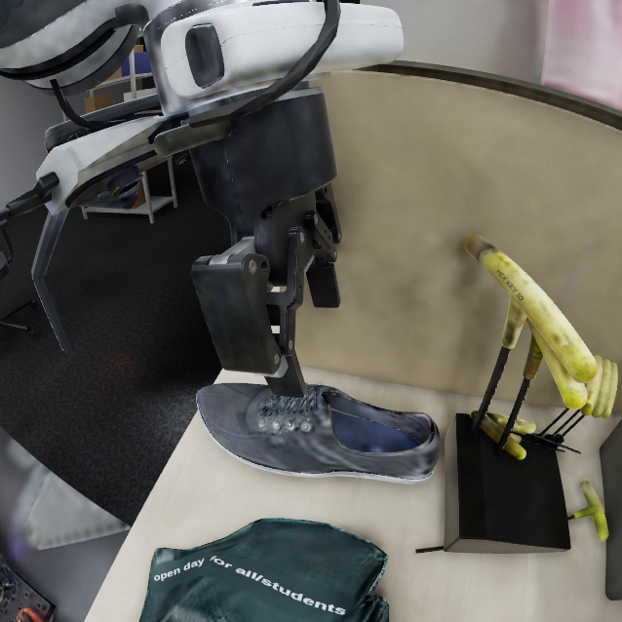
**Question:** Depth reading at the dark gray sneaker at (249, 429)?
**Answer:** 301 millimeters

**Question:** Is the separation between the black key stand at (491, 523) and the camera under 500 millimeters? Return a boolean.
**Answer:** True

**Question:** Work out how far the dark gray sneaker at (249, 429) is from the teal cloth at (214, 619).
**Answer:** 170 millimeters

